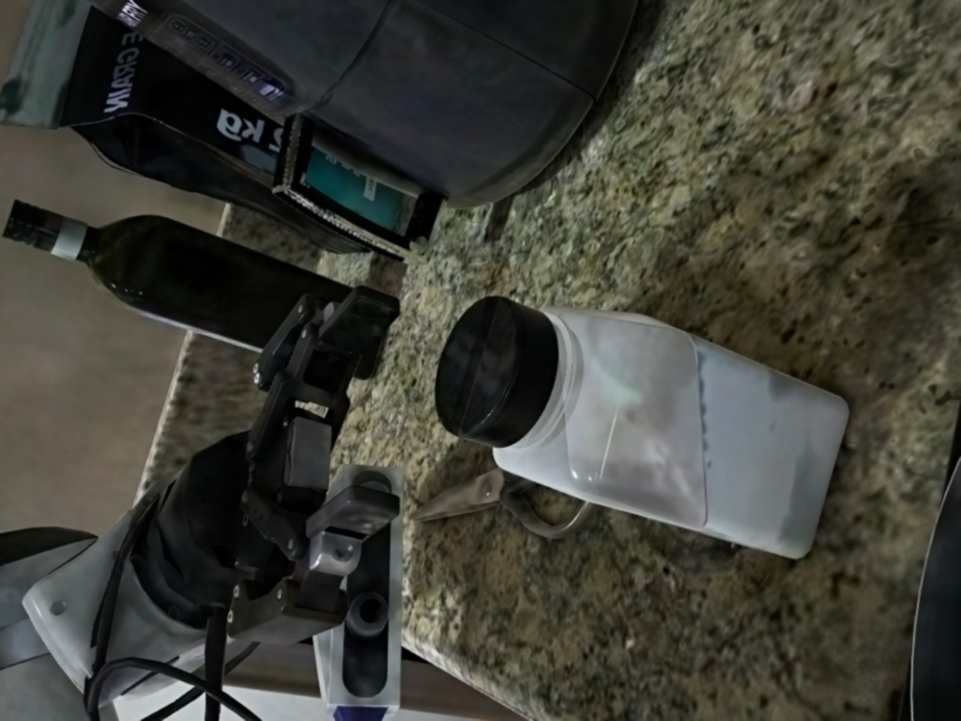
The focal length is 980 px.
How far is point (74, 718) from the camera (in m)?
0.472
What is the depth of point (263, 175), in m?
0.855
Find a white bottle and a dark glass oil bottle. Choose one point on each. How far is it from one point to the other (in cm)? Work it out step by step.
White bottle: at (594, 379), depth ≈ 36.4 cm
Dark glass oil bottle: at (147, 276), depth ≈ 74.9 cm
Difference in the image plane ≈ 30.5 cm
Depth difference = 74.9 − 36.4 = 38.5 cm
Total distance = √(difference in the image plane² + depth difference²) = √(30.5² + 38.5²) = 49.1 cm
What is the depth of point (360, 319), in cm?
41.7
